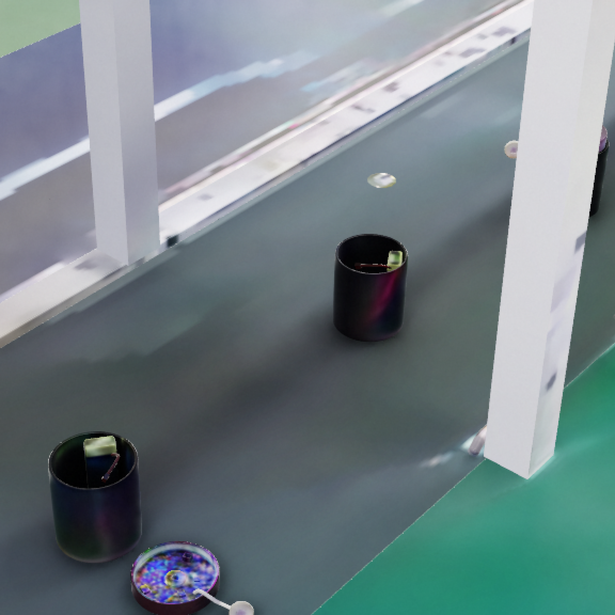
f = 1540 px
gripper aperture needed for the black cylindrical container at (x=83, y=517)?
around 6 cm
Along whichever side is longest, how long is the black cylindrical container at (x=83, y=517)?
around 9 cm
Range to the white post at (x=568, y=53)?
around 96 cm
